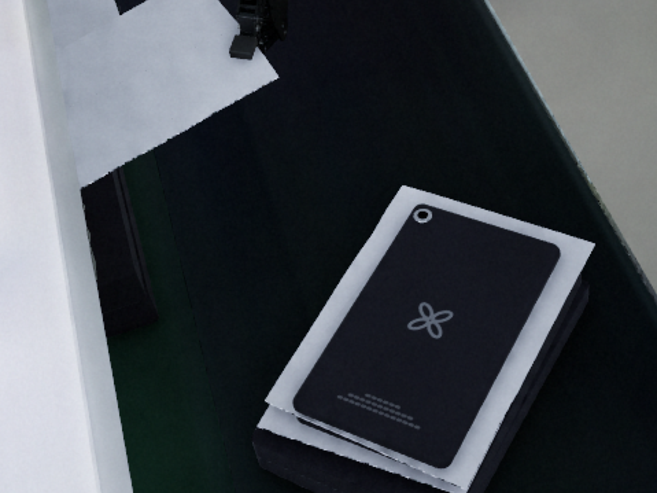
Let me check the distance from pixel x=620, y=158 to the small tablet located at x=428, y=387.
about 133.1cm
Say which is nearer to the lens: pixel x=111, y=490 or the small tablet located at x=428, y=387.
pixel x=111, y=490
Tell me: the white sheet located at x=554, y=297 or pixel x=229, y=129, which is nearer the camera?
the white sheet located at x=554, y=297
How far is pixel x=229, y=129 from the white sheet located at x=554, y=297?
about 39.4cm
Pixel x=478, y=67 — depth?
about 117.4cm
